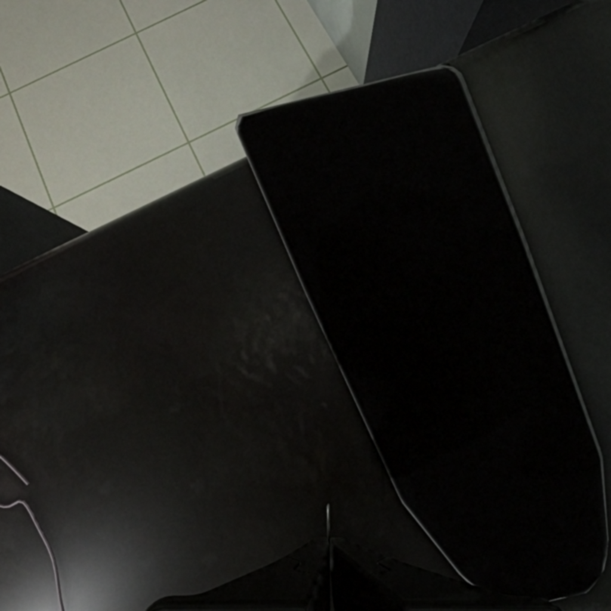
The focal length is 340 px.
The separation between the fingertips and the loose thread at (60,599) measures 12.0 cm.
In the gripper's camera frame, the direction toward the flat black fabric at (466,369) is up.
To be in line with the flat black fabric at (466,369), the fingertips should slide 5.9 cm right.
